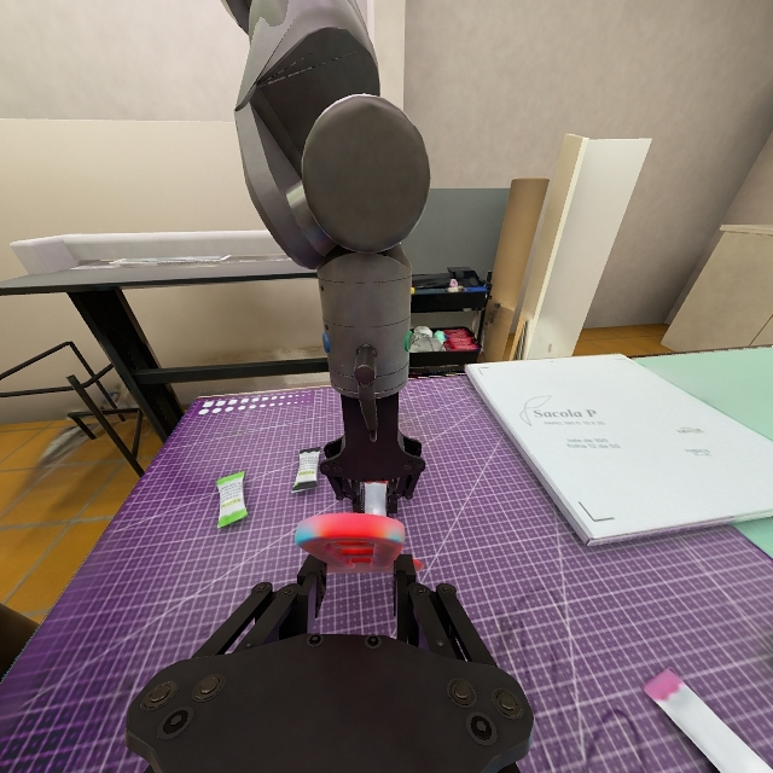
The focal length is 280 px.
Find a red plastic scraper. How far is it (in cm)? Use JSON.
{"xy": [355, 542], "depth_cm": 10.4}
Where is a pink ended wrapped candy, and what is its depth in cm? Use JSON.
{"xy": [685, 710], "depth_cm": 16.7}
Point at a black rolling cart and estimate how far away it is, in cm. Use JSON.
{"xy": [459, 290], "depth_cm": 119.0}
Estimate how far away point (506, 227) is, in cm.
127.1
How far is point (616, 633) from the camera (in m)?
0.205
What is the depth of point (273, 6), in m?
0.138
